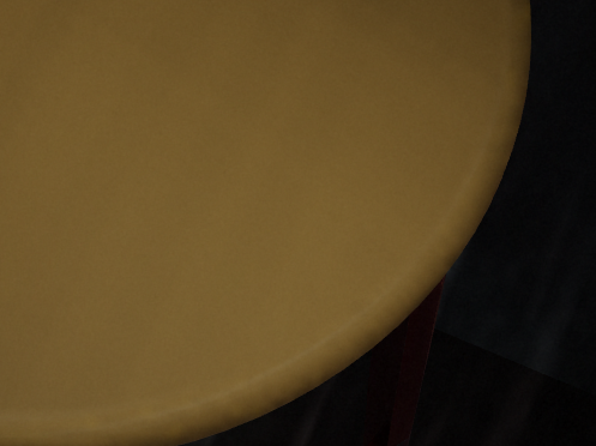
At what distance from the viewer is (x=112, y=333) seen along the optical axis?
2.196 feet

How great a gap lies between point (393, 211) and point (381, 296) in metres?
0.029

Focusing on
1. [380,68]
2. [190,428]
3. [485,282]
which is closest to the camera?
[190,428]

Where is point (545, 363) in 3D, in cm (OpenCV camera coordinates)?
(15.0, 8.5, 139.0)

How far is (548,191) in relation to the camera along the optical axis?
144.3cm

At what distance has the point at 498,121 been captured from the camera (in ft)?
2.346

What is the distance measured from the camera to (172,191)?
69.2 centimetres

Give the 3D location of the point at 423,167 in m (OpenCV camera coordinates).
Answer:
(0.039, -0.017, 0.705)

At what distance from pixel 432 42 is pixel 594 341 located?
70.1cm

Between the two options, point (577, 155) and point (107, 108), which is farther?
point (577, 155)

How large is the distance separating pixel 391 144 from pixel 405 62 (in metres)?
0.030

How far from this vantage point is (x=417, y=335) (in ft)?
3.277

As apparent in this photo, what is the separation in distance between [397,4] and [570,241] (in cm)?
71.6

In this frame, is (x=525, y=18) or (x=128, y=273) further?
(x=525, y=18)

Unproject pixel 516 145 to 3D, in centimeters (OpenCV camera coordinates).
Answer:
(13.9, -4.9, 145.6)

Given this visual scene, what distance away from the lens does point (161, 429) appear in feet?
2.169

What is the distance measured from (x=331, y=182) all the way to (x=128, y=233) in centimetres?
6.4

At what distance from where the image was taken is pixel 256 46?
718mm

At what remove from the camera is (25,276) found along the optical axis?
67.5 centimetres

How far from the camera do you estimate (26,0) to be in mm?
718

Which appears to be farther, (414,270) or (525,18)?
(525,18)

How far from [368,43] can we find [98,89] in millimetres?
87

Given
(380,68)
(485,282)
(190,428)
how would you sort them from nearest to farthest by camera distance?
(190,428) < (380,68) < (485,282)
